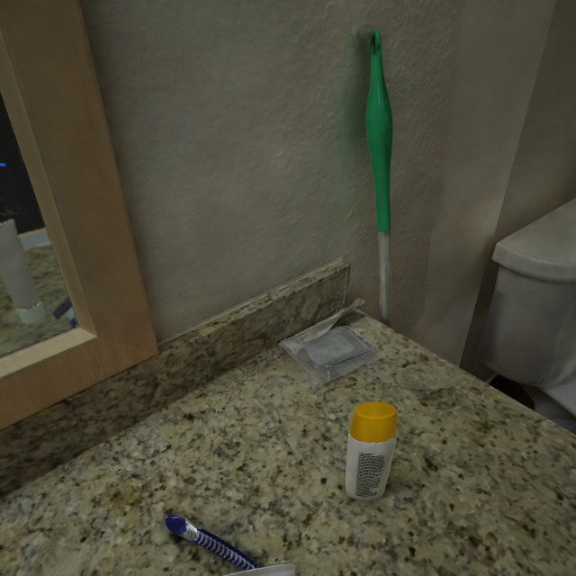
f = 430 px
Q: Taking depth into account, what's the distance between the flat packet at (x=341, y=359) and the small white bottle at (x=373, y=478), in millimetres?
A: 195 millimeters
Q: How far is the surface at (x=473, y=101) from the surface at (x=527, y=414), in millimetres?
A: 519 millimeters
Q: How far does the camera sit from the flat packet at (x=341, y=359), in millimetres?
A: 577 millimeters
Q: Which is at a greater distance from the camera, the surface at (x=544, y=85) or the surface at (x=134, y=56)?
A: the surface at (x=544, y=85)
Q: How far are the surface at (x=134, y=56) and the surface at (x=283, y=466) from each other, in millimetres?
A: 410 millimeters
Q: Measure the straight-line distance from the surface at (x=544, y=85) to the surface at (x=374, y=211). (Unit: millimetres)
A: 530 millimeters
